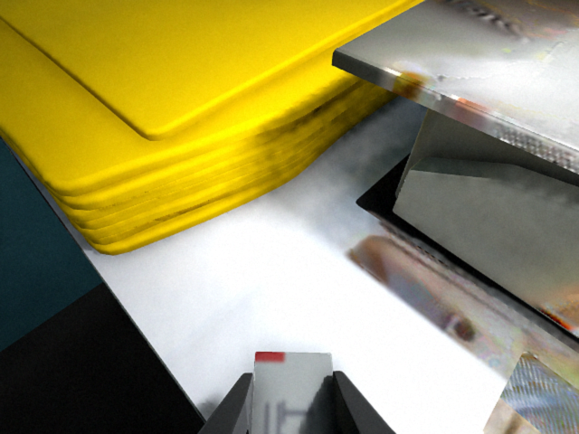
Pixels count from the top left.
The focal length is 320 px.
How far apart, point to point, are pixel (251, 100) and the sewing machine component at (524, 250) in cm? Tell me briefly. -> Around 13.1 centimetres.
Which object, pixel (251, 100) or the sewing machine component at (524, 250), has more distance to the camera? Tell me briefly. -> It would be pixel (251, 100).
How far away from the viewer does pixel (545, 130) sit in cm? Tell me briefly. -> About 7.1 centimetres.
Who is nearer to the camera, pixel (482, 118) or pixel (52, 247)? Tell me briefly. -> Pixel (482, 118) is the nearer one.
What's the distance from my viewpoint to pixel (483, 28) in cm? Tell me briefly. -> Close to 10.2 centimetres.
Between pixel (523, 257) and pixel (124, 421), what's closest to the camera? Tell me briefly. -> Closer: pixel (523, 257)
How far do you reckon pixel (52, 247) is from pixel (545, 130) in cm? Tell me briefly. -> Around 92.1 centimetres, point to point.
